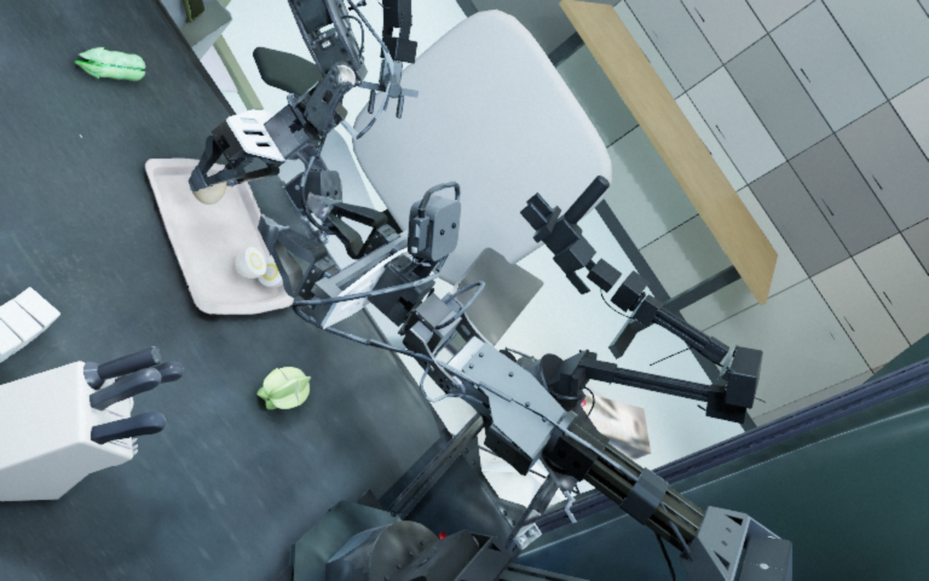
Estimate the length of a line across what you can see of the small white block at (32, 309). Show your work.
Physical span ≈ 3.9 cm
Endpoints: (19, 294), (47, 328)
Apparent span = √((47 - 19)² + (328 - 294)²) = 44 px
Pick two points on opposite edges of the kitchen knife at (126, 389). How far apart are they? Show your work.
Physical span ≈ 5.8 cm
Endpoints: (90, 407), (159, 373)
Apparent span = √((159 - 90)² + (407 - 373)²) = 77 px
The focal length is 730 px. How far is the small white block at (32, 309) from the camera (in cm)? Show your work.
Depth = focal length × physical span / apparent span = 730 × 3.9 / 44 = 64.7 cm
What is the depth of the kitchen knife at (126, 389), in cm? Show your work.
Depth = focal length × physical span / apparent span = 730 × 5.8 / 77 = 55.0 cm
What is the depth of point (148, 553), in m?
0.683
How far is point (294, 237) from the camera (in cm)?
63.4
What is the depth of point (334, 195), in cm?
82.7
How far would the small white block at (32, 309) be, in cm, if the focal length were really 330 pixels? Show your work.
Depth = focal length × physical span / apparent span = 330 × 3.9 / 44 = 29.2 cm
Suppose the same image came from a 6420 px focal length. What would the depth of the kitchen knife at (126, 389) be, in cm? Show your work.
Depth = focal length × physical span / apparent span = 6420 × 5.8 / 77 = 483.6 cm
